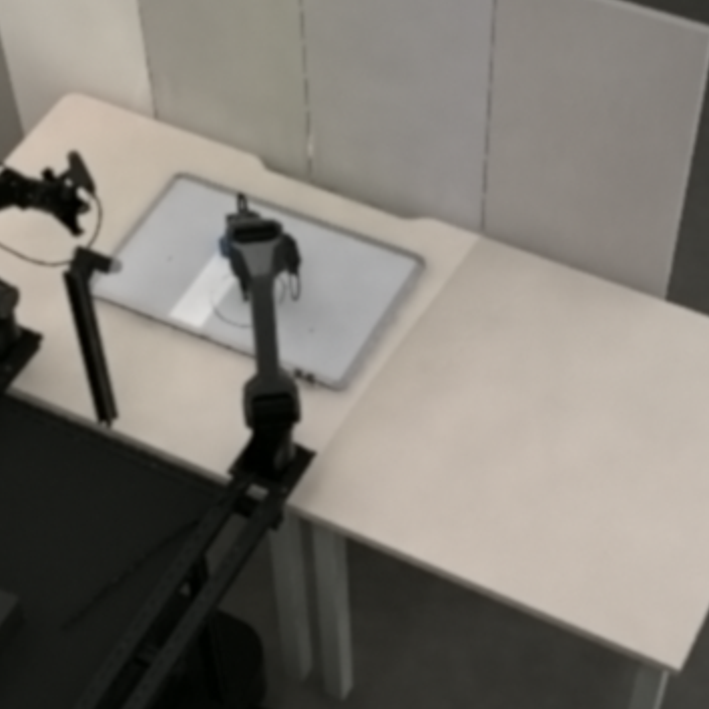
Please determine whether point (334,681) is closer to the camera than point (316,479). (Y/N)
N
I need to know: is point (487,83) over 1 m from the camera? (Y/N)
Y
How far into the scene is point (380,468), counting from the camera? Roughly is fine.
3.0 m
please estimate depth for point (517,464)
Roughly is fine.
3.0 m
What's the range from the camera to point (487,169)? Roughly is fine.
3.3 m
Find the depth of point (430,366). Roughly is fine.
3.2 m
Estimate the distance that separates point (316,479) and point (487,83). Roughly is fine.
0.8 m
